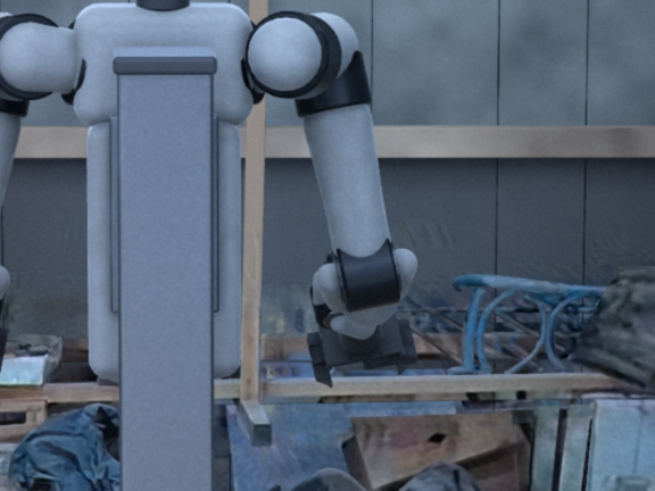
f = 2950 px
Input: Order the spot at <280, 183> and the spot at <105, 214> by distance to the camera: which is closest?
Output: The spot at <105, 214>.
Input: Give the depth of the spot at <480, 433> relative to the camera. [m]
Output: 5.60 m.
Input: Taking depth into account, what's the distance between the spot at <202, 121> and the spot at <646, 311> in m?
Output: 2.35 m.
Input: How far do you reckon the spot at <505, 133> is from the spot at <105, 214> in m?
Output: 2.56 m.
